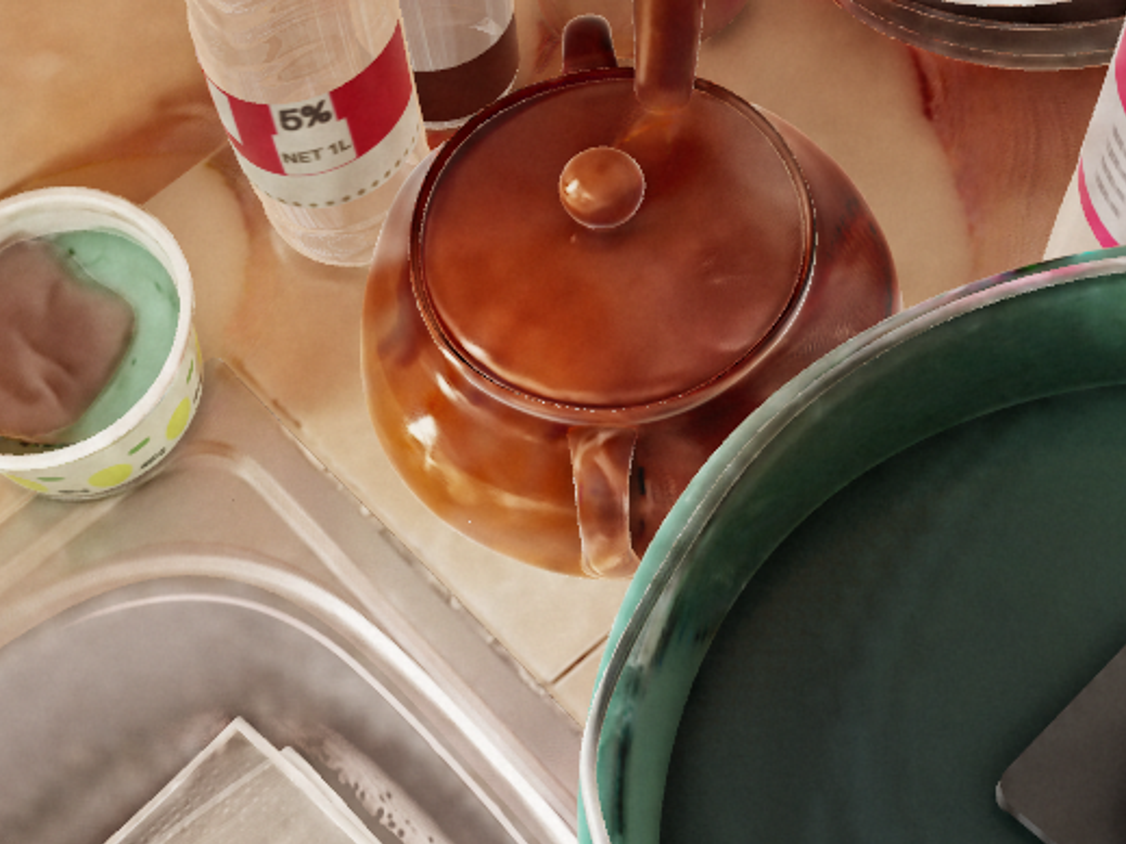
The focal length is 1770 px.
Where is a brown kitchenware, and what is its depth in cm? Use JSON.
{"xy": [660, 77], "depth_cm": 64.9}
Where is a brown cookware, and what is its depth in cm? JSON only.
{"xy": [584, 300], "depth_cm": 61.6}
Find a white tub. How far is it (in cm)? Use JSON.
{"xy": [159, 270], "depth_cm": 75.7}
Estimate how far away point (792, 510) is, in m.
0.457
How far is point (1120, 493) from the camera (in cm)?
45.2
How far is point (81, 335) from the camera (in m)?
0.757
